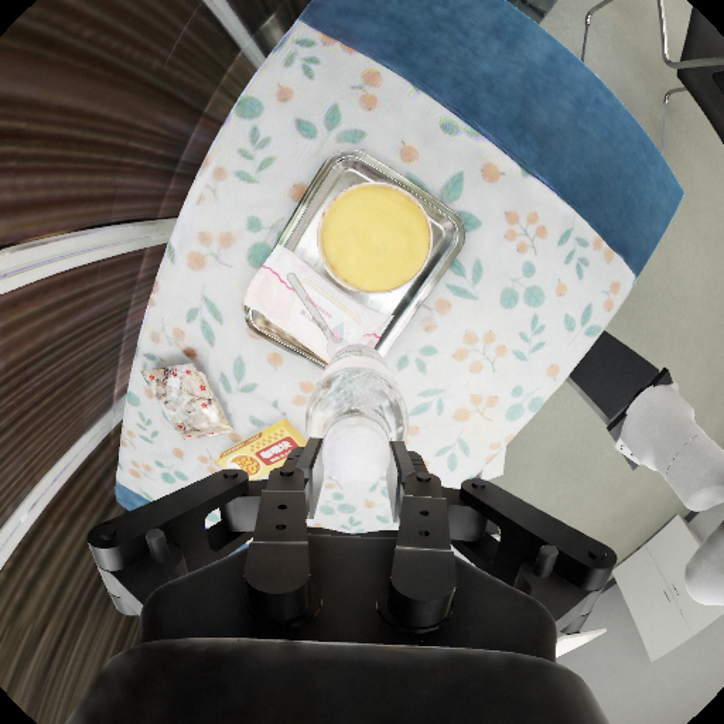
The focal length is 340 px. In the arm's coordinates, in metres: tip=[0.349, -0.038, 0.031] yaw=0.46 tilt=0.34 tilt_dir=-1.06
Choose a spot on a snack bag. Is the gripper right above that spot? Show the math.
Snack bag: pixel (200, 416)
Spot straight below the gripper: (357, 357)
Gap right in the image ≈ -0.225 m
Gap up in the image ≈ -0.173 m
Image right, in the arm's axes = (cos(yaw), sin(yaw)) = (cos(0.46), sin(0.46)) = (0.896, 0.444)
Image up, in the arm's axes = (-sin(yaw), cos(yaw)) = (-0.444, 0.896)
Move = gap right × image right + gap up × image up = -0.225 × (0.896, 0.444) + (-0.173) × (-0.444, 0.896) = (-0.125, -0.255) m
New position = tip + move = (0.349, -0.038) + (-0.125, -0.255) = (0.224, -0.293) m
Distance to move = √((-0.125)² + (-0.255)²) = 0.284 m
Lined up (within 0.02 m)? 0.284 ≥ 0.02, so no
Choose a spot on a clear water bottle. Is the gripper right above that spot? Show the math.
Clear water bottle: pixel (365, 388)
Spot straight below the gripper: (357, 357)
Gap right in the image ≈ 0.004 m
Gap up in the image ≈ 0.018 m, ignoring height (the point only appears below the landing spot because of the viewpoint)
Image right, in the arm's axes = (cos(yaw), sin(yaw)) = (cos(0.46), sin(0.46)) = (0.896, 0.444)
Image up, in the arm's axes = (-sin(yaw), cos(yaw)) = (-0.444, 0.896)
Move = gap right × image right + gap up × image up = 0.004 × (0.896, 0.444) + 0.018 × (-0.444, 0.896) = (-0.004, 0.018) m
New position = tip + move = (0.349, -0.038) + (-0.004, 0.018) = (0.345, -0.020) m
Distance to move = √((-0.004)² + 0.018²) = 0.018 m
Lined up (within 0.02 m)? 0.018 < 0.02, so yes
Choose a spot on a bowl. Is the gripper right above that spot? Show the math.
Bowl: pixel (371, 259)
Spot straight below the gripper: (357, 357)
Gap right in the image ≈ 0.011 m
Gap up in the image ≈ 0.050 m
Image right, in the arm's axes = (cos(yaw), sin(yaw)) = (cos(0.46), sin(0.46)) = (0.896, 0.444)
Image up, in the arm's axes = (-sin(yaw), cos(yaw)) = (-0.444, 0.896)
Move = gap right × image right + gap up × image up = 0.011 × (0.896, 0.444) + 0.050 × (-0.444, 0.896) = (-0.012, 0.050) m
New position = tip + move = (0.349, -0.038) + (-0.012, 0.050) = (0.337, 0.012) m
Distance to move = √((-0.012)² + 0.050²) = 0.051 m
Lined up (within 0.02 m)? 0.051 ≥ 0.02, so no
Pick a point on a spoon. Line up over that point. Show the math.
Spoon: pixel (333, 344)
Spot straight below the gripper: (357, 357)
Gap right in the image ≈ -0.028 m
Gap up in the image ≈ -0.049 m, ignoring height (the point only appears above the landing spot because of the viewpoint)
Image right, in the arm's axes = (cos(yaw), sin(yaw)) = (cos(0.46), sin(0.46)) = (0.896, 0.444)
Image up, in the arm's axes = (-sin(yaw), cos(yaw)) = (-0.444, 0.896)
Move = gap right × image right + gap up × image up = -0.028 × (0.896, 0.444) + (-0.049) × (-0.444, 0.896) = (-0.003, -0.056) m
New position = tip + move = (0.349, -0.038) + (-0.003, -0.056) = (0.346, -0.094) m
Distance to move = √((-0.003)² + (-0.056)²) = 0.056 m
Lined up before the move (within 0.02 m)? 0.056 ≥ 0.02, so no
